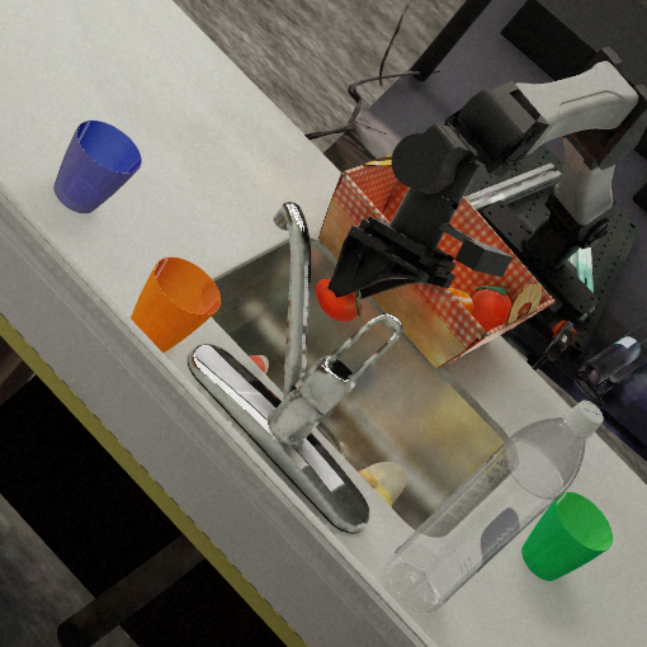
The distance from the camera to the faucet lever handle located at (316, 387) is 172 centimetres.
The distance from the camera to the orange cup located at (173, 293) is 178 centimetres.
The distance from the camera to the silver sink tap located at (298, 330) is 177 centimetres.
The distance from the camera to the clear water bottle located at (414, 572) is 170 centimetres.
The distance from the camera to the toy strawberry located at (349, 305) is 188 centimetres.
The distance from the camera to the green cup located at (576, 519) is 190 centimetres.
